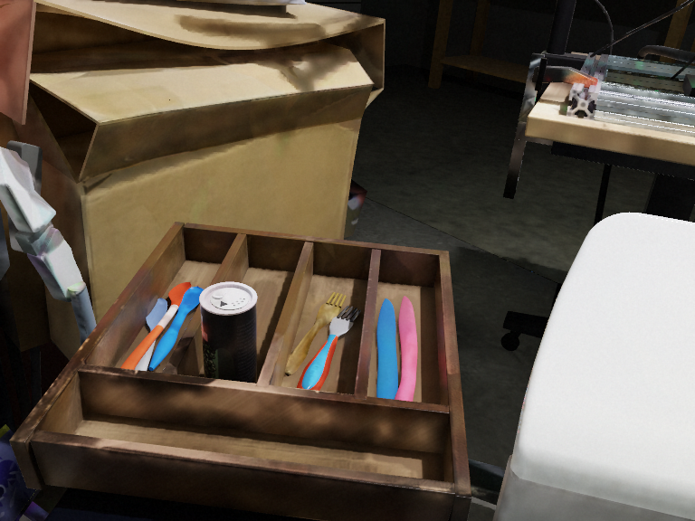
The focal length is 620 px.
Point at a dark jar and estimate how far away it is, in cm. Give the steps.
Position in the image: (223, 345)
Edge pixels: (202, 344), (256, 343)
Size in pixels = sqrt((256 - 202)**2 + (344 - 343)**2) = 54 px
Real size ~ 4.0 cm
Depth = focal length * real size / size in pixels = 620 * 4.0 / 54 = 45.9 cm
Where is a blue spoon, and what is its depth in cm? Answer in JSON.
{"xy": [163, 350], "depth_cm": 52.0}
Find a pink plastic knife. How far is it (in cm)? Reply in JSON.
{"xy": [408, 389], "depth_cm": 50.3}
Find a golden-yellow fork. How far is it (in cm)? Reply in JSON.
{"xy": [330, 310], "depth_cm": 59.7}
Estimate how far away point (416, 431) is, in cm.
44.6
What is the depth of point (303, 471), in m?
0.382
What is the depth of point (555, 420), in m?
0.260
